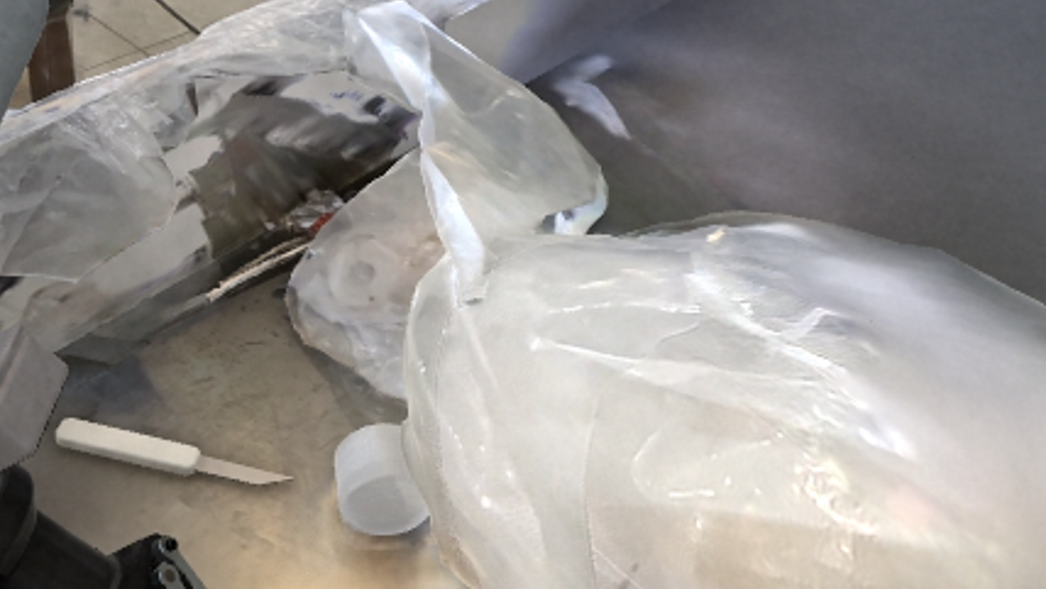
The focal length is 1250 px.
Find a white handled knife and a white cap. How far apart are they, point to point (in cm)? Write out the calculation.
White handled knife: pixel (186, 458), depth ≈ 75.0 cm
White cap: pixel (380, 492), depth ≈ 70.1 cm
Offset across the image ≈ 11.8 cm
Depth offset = 75.0 − 70.1 = 4.9 cm
Straight-line distance = √(offset across the image² + depth offset²) = √(11.8² + 4.9²) = 12.8 cm
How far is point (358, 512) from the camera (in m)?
0.71
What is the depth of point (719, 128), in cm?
110.4
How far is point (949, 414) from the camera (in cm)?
60.5
